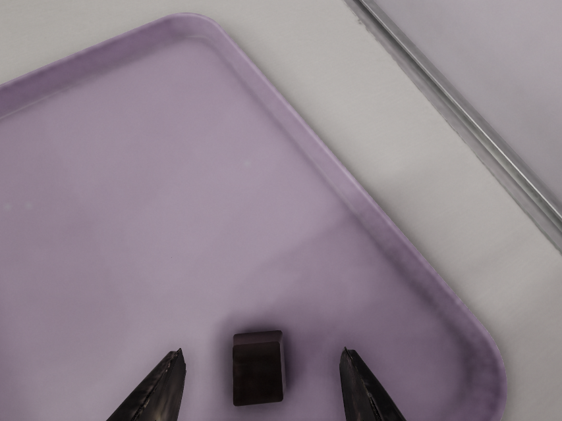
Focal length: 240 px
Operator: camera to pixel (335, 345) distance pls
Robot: It's roughly 12.4 cm from the lens.
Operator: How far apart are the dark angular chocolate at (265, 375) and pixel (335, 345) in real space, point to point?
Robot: I'd say 4.0 cm.
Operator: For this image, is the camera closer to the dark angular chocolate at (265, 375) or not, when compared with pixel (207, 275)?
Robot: yep
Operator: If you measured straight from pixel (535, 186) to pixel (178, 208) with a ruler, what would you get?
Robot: Looks like 25.6 cm.
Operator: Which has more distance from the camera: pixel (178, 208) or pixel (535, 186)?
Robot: It's pixel (535, 186).
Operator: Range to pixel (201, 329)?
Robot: Estimated at 12.3 cm.
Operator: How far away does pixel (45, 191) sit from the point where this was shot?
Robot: About 14.2 cm.
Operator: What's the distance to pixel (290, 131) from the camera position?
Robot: Estimated at 15.9 cm.
